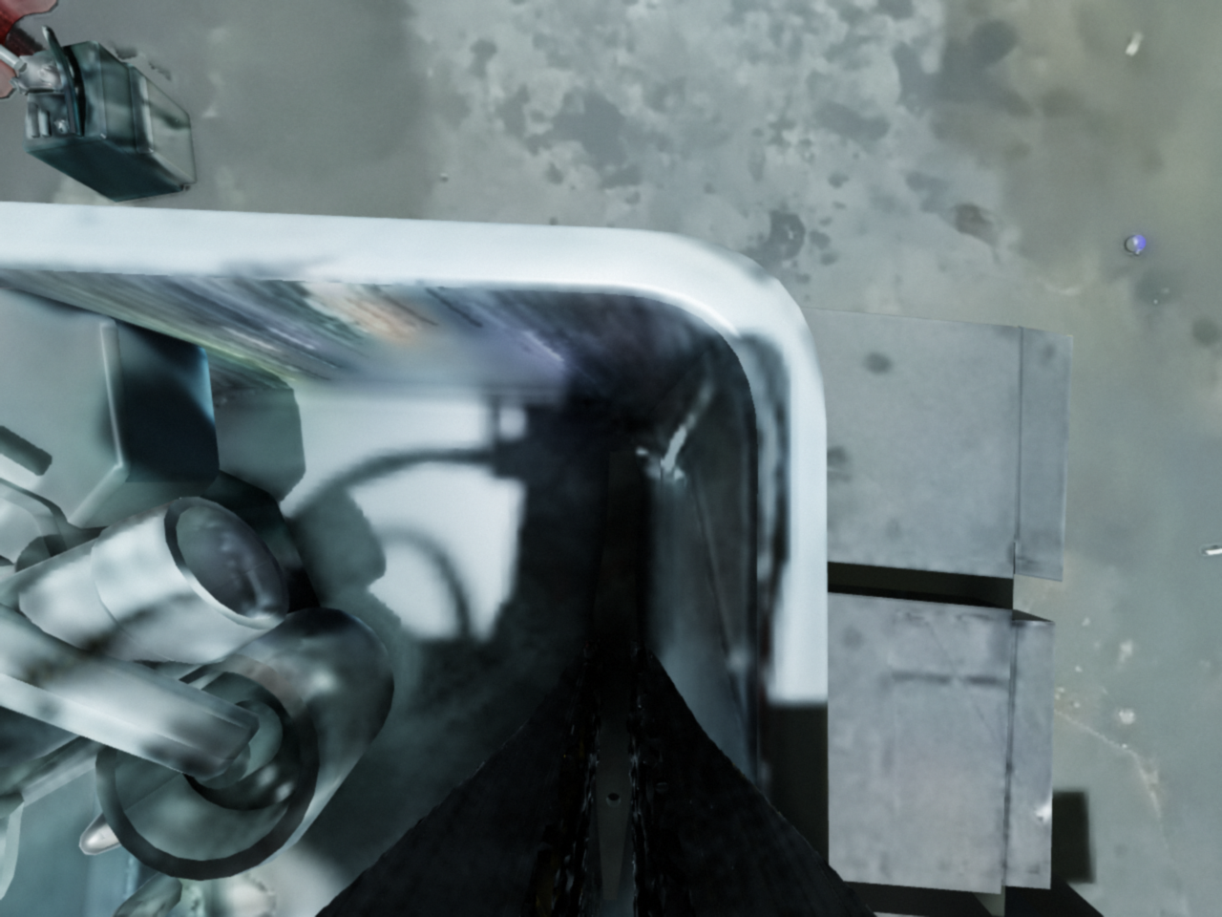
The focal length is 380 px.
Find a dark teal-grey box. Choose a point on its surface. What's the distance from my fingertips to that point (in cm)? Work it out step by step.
Where the fingertips would meet: pixel (615, 667), depth: about 8.9 cm
Dark teal-grey box: pixel (108, 153), depth: about 37.2 cm
Forward = object depth - fingertip depth = 37.2 - 8.9 = 28.3 cm
Right of the fingertips: about -49.2 cm
Down from the fingertips: about -34.6 cm
Distance = sqrt(forward^2 + right^2 + down^2) = sqrt(28.3^2 + (-49.2)^2 + (-34.6)^2) = 66.5 cm
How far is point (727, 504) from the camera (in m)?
0.074
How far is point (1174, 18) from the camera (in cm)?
45.1
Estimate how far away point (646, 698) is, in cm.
6.2
